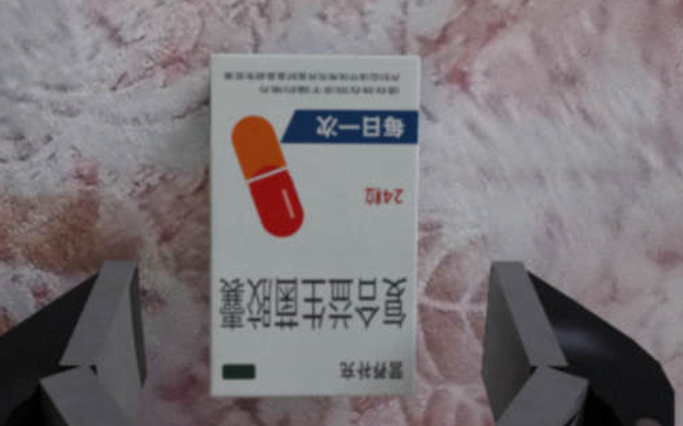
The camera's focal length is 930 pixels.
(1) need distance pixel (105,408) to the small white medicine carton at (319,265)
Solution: 5.6 cm.
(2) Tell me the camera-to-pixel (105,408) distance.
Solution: 13.8 cm.
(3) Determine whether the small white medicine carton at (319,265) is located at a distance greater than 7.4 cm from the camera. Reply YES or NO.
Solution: YES.
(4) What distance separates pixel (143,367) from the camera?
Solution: 19.0 cm.
